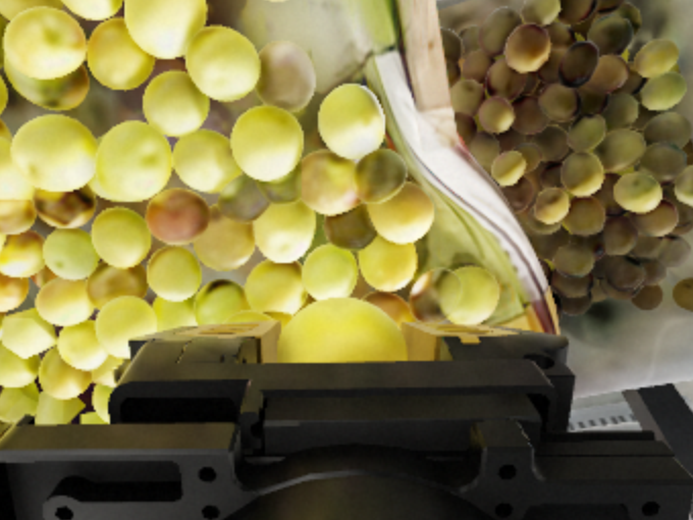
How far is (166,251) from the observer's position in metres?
0.32

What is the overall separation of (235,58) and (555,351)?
0.22 m

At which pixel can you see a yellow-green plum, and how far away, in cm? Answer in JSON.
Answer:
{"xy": [276, 147], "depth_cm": 28.3}

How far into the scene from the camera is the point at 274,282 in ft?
1.08

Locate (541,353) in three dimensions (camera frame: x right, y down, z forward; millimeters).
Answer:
(37, 18, 106)

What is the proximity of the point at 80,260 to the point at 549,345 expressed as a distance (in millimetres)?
299

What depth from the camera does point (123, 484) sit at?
7.7 cm

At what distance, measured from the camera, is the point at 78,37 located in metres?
0.27

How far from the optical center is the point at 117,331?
1.062 ft

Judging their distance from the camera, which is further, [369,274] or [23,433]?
[369,274]

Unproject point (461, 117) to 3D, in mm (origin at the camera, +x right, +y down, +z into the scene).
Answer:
(110, -138, 528)

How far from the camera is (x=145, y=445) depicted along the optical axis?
72 millimetres

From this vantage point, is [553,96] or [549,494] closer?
[549,494]

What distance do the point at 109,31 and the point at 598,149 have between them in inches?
17.12

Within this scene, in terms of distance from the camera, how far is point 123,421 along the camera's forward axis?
8.8 centimetres

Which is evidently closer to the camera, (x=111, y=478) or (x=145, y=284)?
(x=111, y=478)

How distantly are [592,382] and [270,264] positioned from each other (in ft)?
1.22

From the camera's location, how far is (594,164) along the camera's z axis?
504mm
